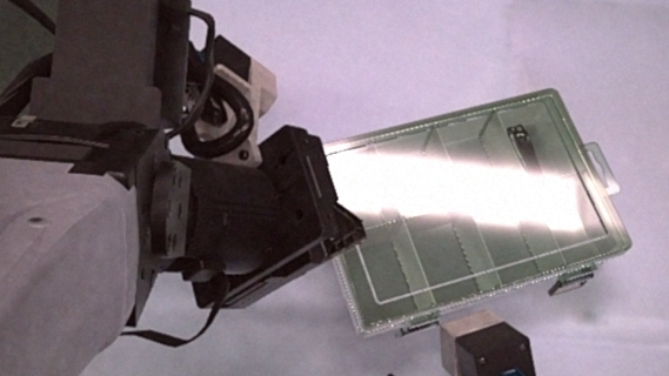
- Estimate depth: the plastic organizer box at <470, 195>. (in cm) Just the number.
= 52.7
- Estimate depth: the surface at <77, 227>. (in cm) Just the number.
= 20.0
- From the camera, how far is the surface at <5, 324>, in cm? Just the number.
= 15.7
